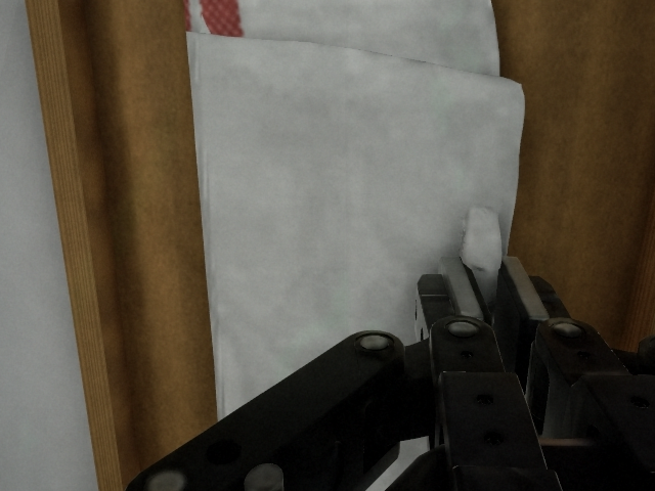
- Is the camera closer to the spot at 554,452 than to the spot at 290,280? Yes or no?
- yes
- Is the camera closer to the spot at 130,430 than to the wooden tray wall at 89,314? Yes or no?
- no
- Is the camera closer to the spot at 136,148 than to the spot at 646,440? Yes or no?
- no
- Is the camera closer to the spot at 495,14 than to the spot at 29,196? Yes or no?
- yes
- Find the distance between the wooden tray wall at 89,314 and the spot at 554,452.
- 14.1 centimeters
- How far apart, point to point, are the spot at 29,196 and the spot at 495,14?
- 15.1 centimeters
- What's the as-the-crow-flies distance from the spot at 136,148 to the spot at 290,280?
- 5.9 centimeters
